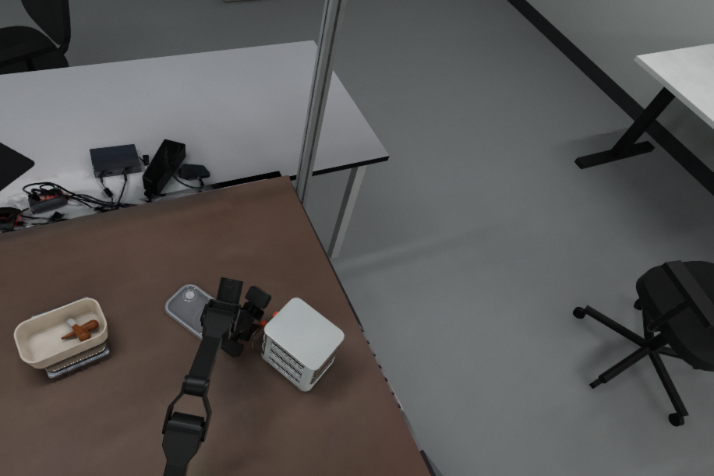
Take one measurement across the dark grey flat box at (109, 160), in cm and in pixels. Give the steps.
Physical span ≈ 14.7 cm
Edges: (92, 163), (138, 157)
Span in pixels = sqrt((138 - 92)^2 + (163 - 157)^2) = 46 px
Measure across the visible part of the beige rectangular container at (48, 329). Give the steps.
Physical span ≈ 12.4 cm
Edges: (52, 311), (70, 356)
Span in pixels = sqrt((70 - 52)^2 + (356 - 311)^2) = 48 px
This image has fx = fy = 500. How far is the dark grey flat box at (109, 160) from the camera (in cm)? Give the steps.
Depth = focal length * physical span / span in pixels = 500 * 14.7 / 46 = 159.8 cm
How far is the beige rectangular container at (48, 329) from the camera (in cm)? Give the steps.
Depth = focal length * physical span / span in pixels = 500 * 12.4 / 48 = 129.2 cm
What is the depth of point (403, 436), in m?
1.29
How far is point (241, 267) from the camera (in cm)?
151.6
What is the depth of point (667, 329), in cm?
196.5
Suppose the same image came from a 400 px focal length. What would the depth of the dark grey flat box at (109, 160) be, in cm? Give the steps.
Depth = focal length * physical span / span in pixels = 400 * 14.7 / 46 = 127.8 cm
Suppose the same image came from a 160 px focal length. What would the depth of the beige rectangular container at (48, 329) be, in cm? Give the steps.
Depth = focal length * physical span / span in pixels = 160 * 12.4 / 48 = 41.3 cm
